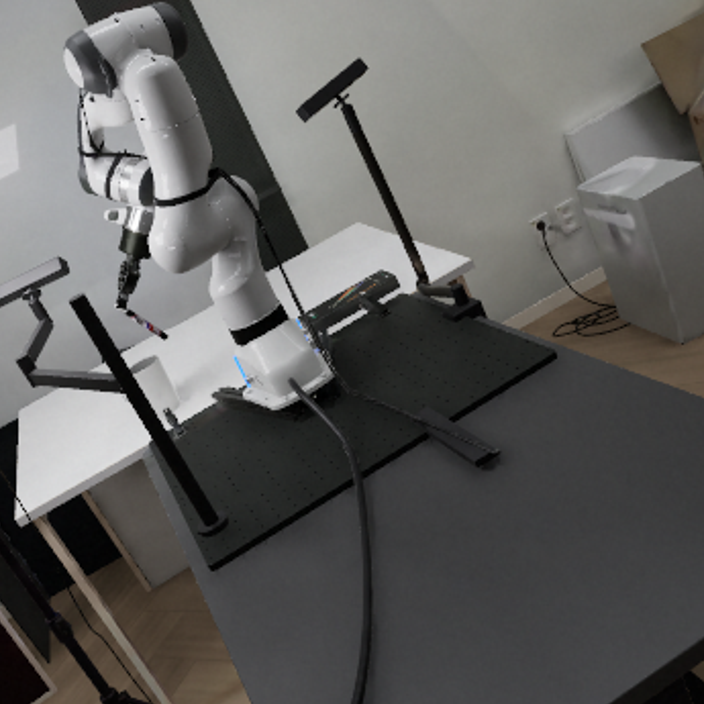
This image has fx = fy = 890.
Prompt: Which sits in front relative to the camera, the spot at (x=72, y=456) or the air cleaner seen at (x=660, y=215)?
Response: The spot at (x=72, y=456) is closest.

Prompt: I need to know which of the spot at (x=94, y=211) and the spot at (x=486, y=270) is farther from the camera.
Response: I'd go with the spot at (x=486, y=270).

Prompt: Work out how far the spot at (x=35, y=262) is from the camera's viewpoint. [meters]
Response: 2.82 m or so.

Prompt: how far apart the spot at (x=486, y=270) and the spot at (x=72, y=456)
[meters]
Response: It comes to 1.78 m.

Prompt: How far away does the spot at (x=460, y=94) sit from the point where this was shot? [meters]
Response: 3.12 m from the camera.

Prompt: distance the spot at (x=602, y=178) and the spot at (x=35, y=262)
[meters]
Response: About 1.85 m, straight-line.

